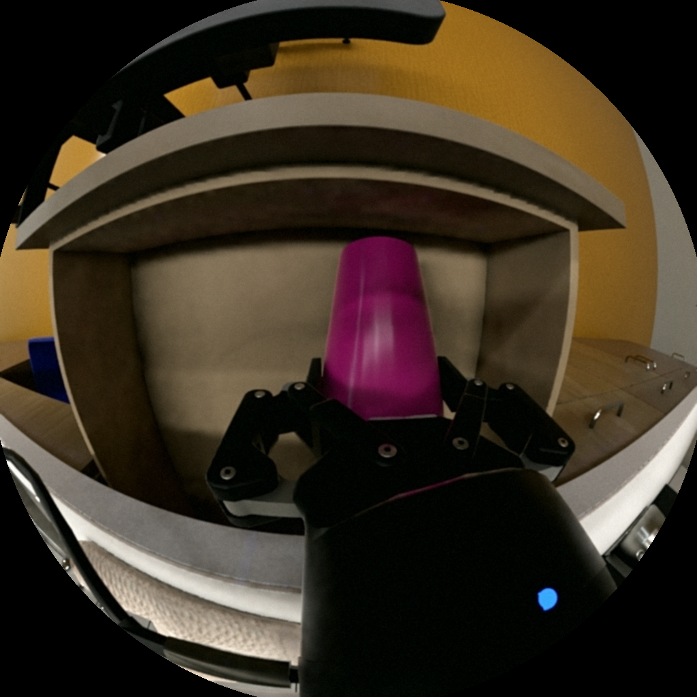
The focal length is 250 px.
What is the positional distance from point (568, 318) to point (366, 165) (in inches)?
5.70

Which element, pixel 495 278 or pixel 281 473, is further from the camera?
pixel 281 473

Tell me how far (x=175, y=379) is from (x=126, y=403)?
0.064 metres

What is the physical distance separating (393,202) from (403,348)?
81mm

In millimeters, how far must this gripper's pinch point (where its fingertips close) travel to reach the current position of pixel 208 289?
162

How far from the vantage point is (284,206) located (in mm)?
127

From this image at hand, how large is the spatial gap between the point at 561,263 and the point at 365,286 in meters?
0.130

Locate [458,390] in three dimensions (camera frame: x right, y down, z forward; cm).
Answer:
(6.1, 2.3, 12.7)

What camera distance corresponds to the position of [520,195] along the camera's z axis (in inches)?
3.61

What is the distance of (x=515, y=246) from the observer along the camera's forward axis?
0.156m

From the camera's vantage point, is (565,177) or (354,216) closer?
(565,177)

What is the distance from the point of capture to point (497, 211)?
0.347ft

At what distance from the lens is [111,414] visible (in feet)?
0.508

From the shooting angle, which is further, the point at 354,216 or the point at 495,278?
the point at 495,278

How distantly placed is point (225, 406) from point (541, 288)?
294 mm

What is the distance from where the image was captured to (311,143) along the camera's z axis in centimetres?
7.2

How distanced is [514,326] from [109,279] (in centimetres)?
36.4

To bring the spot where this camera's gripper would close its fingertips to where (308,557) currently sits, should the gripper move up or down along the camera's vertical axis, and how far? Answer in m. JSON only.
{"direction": "down", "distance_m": 0.037}

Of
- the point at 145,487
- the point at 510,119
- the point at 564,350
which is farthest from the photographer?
the point at 510,119

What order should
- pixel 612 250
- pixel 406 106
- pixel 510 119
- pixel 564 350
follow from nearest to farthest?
pixel 406 106 → pixel 564 350 → pixel 510 119 → pixel 612 250

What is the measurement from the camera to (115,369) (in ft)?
0.547

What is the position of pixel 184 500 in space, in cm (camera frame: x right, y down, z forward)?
(-23.3, 21.6, 25.1)

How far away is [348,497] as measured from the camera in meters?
0.062

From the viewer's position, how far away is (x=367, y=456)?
0.071 metres

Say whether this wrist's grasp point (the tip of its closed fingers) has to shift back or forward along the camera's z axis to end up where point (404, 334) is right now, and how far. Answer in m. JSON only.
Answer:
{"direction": "back", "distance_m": 0.042}

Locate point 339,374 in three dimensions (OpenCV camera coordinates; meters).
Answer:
(-0.005, 0.014, 0.134)

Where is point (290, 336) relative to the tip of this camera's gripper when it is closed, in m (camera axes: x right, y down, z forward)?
(-0.071, -0.021, 0.039)
